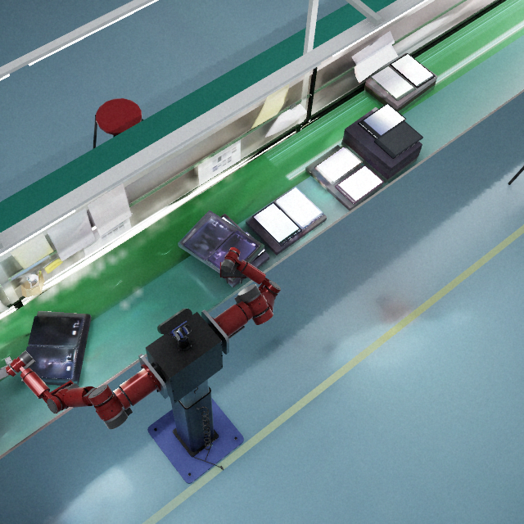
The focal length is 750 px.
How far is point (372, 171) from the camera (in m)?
4.45
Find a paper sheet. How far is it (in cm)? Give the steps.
Pixel: (107, 217)
Edges: (93, 220), (127, 199)
Span in the image = √((127 - 93)² + (220 - 199)²) = 40 px
True span ≈ 21.0 cm
Depth = focal length · true span / span in the image = 750 · 21.0 / 40 = 393.8 cm
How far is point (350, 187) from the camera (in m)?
4.39
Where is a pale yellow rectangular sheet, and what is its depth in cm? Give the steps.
Pixel: (33, 248)
Edges: (17, 261), (48, 242)
Span in the image = √((48 - 17)² + (261 - 242)²) = 36 px
True span ≈ 17.4 cm
Depth = focal length · true span / span in the image = 750 · 17.4 / 36 = 362.5 cm
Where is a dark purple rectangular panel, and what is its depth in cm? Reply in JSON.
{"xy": [203, 241], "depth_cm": 411.8}
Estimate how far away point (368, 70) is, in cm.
458.4
